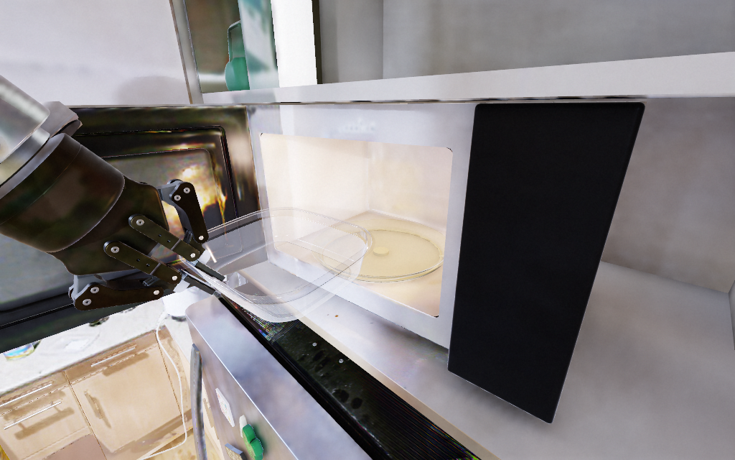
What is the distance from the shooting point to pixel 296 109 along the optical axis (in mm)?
441

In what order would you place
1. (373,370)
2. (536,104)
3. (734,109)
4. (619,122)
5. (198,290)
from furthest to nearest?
(198,290), (734,109), (373,370), (536,104), (619,122)

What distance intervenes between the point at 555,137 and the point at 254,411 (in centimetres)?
48.2

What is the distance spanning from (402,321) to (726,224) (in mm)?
562

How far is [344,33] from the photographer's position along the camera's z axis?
789mm

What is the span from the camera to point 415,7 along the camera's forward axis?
0.792 m

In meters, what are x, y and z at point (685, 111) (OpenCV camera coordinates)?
(0.518, -0.193, 0.514)

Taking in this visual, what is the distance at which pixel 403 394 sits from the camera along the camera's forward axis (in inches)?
14.73

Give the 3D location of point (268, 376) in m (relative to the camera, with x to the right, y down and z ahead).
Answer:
(-0.149, 0.221, 0.478)

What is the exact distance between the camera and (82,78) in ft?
1.619

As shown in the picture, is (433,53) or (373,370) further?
(433,53)

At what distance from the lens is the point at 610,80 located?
0.184 metres

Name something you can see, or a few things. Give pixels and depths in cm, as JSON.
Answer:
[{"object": "green magnet", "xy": [250, 438], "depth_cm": 46.2}, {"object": "clear plastic container", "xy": [271, 277], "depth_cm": 38.7}]

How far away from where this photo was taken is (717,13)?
0.466 m

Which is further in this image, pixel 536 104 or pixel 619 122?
pixel 536 104

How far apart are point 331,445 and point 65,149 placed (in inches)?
15.28

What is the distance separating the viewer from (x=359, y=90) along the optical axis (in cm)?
32.2

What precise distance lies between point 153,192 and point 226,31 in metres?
0.481
